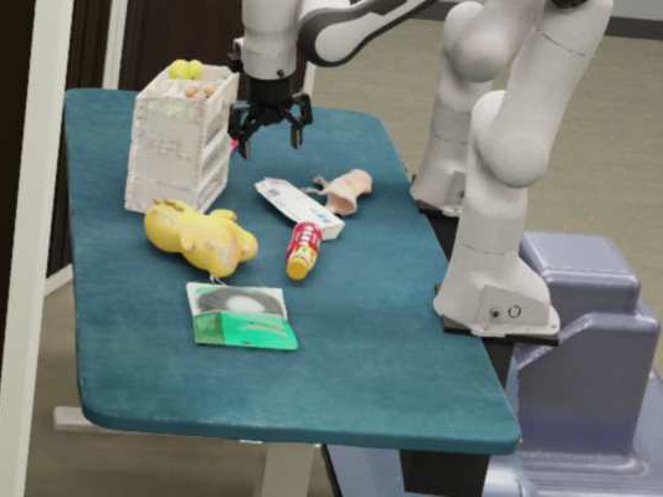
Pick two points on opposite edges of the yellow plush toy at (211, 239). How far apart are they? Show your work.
Real span ≈ 19.5 cm
Edge pixels: (154, 203), (244, 260)
Span in the image = √((244 − 154)² + (260 − 203)²) = 107 px
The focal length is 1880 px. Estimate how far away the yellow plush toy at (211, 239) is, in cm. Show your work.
Distance from the camera = focal length × real span ÷ span in the image = 1880 × 19.5 ÷ 107 = 342.6 cm
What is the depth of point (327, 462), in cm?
390.2
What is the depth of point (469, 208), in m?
3.222
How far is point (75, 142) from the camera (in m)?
3.801
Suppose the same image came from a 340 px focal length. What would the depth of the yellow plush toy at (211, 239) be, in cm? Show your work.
Distance from the camera = focal length × real span ÷ span in the image = 340 × 19.5 ÷ 107 = 62.0 cm
